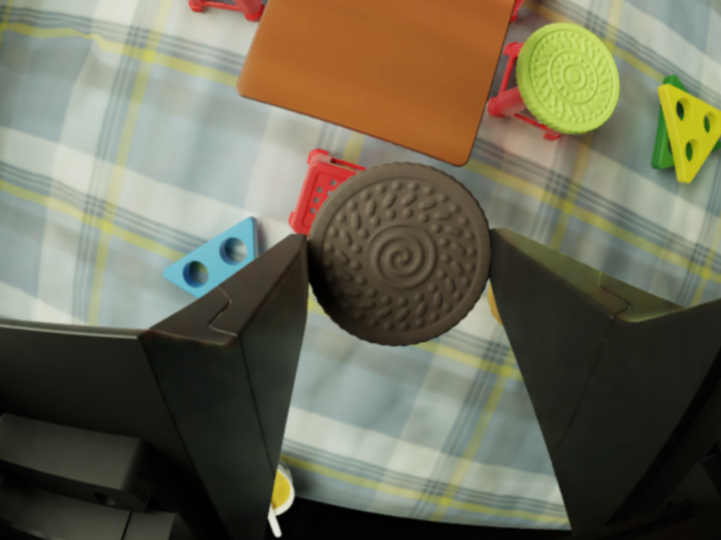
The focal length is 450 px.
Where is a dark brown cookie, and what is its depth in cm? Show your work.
Pixel: (364, 268)
Endpoints: (399, 161), (399, 346)
Apparent size = 346 − 161 = 185 px
Physical size ≈ 4.5 cm
Depth = focal length × physical size ÷ apparent size = 450 × 4.5 ÷ 185 = 10.9 cm
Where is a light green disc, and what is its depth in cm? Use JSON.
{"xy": [564, 74], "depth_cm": 14.8}
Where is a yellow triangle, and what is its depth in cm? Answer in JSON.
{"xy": [667, 92], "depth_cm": 17.7}
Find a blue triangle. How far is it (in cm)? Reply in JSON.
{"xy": [177, 274], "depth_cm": 20.1}
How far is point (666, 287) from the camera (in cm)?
20.6
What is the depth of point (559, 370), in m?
0.073
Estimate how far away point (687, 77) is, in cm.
19.1
